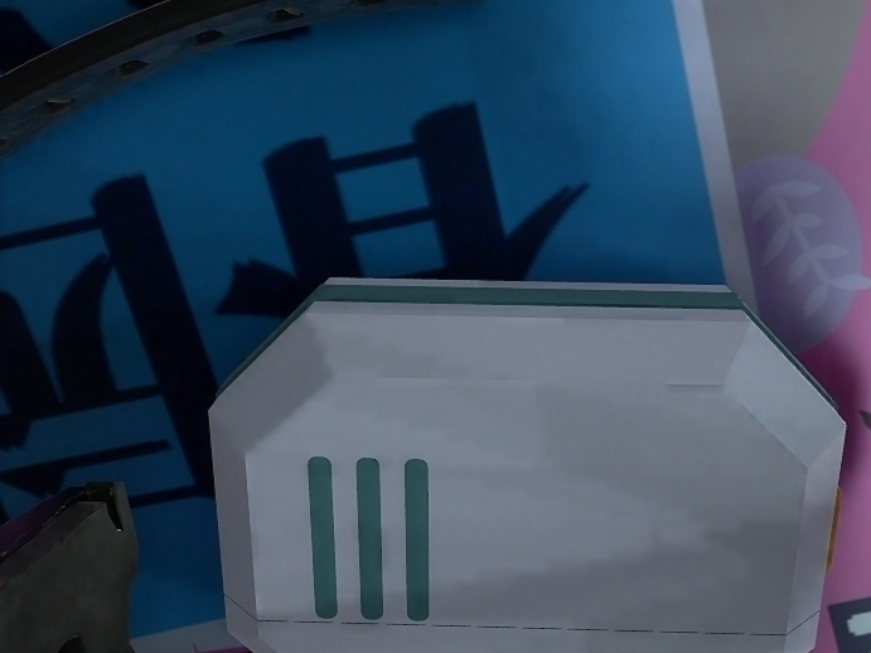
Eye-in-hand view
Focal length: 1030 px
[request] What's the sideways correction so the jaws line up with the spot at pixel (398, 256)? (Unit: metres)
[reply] 0.015 m to the left.
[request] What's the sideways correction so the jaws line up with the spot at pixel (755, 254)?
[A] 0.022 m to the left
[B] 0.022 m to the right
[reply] [B]
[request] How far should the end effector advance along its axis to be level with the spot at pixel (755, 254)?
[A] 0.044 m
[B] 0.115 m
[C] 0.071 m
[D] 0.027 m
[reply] [D]
